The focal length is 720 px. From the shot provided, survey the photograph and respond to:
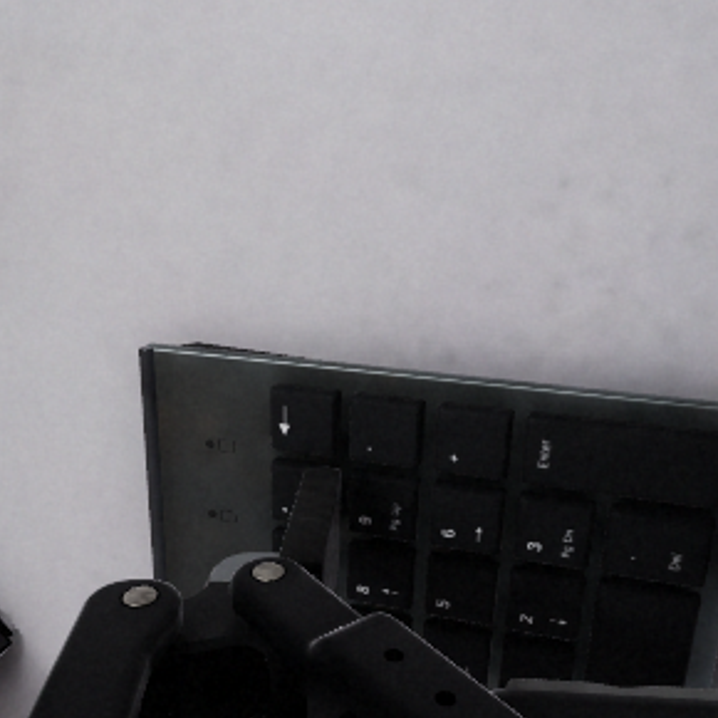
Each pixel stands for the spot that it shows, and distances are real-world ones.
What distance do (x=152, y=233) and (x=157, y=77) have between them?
0.124ft

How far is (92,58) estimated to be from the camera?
182mm

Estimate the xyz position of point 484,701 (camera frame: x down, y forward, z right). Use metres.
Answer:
(0.039, 0.080, 0.014)

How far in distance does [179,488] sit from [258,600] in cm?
8.5

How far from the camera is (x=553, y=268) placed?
157 millimetres

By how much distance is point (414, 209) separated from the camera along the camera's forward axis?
0.16 m

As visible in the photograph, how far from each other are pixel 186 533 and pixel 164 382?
1.61 inches

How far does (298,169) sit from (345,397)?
5.5 centimetres

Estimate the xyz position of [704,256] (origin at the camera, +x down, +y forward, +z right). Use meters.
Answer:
(-0.021, 0.146, 0.069)

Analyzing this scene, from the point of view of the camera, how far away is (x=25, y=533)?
9.25 inches

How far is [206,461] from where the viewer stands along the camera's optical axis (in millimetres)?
179

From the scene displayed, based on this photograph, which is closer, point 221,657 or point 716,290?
point 221,657

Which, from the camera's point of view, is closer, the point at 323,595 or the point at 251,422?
the point at 323,595

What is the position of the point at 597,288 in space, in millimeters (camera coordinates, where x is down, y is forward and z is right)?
(-15, 155, 51)

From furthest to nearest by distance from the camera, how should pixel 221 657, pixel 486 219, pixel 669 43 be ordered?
pixel 486 219, pixel 669 43, pixel 221 657

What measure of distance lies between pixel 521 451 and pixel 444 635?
0.05 meters

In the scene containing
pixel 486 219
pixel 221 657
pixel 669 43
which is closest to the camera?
pixel 221 657

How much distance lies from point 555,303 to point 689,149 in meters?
0.04

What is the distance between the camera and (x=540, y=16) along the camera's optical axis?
5.72 inches

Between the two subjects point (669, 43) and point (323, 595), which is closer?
point (323, 595)

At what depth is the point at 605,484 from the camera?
0.495 ft

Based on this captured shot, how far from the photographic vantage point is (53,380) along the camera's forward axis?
8.41 inches

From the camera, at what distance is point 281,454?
0.17 m
